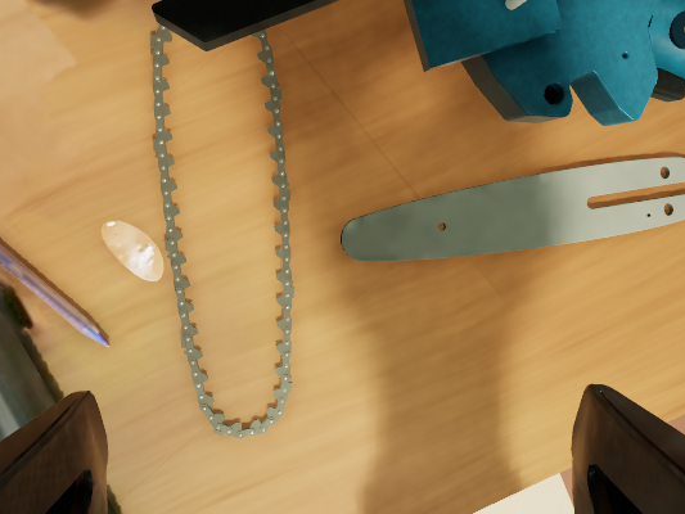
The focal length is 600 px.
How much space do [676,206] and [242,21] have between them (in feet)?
0.837

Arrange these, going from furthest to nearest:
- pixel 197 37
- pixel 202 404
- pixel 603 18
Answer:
pixel 202 404
pixel 603 18
pixel 197 37

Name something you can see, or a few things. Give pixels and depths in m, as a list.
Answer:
- saw chain (193, 330): 0.305 m
- chainsaw guide bar (480, 212): 0.313 m

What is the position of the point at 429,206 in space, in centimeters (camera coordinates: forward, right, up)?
(31.1, 4.5, 2.6)

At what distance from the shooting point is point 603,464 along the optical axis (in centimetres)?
8.6

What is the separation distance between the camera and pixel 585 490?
92mm

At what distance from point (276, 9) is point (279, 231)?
0.428 ft

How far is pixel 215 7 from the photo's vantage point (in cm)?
19.1

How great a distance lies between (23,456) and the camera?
2.91 inches

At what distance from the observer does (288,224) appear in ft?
0.998

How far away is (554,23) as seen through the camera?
0.222 meters

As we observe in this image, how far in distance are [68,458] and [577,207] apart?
0.957 ft

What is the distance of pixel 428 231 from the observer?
31.2 cm

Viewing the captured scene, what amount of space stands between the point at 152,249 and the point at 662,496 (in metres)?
0.267

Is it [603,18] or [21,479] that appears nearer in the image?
[21,479]

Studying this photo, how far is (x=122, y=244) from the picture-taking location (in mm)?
298

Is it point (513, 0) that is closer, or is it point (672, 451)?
point (672, 451)

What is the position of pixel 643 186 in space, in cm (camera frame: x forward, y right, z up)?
(32.1, 16.1, 3.8)
